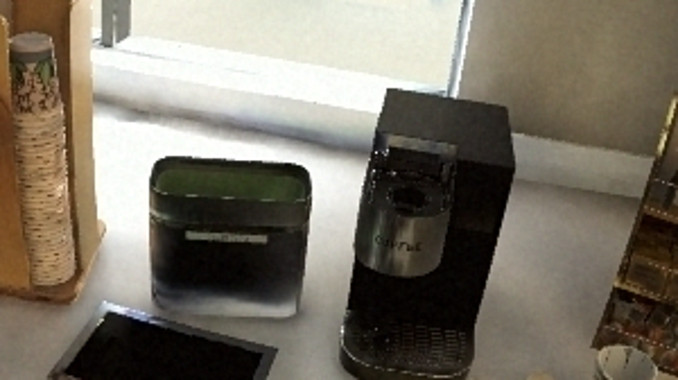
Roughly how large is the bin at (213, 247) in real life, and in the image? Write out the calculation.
True span ≈ 24.6 cm
Edges: (230, 158), (230, 316)
Apparent span = 316 - 158 = 158 px
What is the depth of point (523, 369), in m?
1.028
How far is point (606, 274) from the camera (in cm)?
129.7
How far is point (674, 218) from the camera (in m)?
0.972
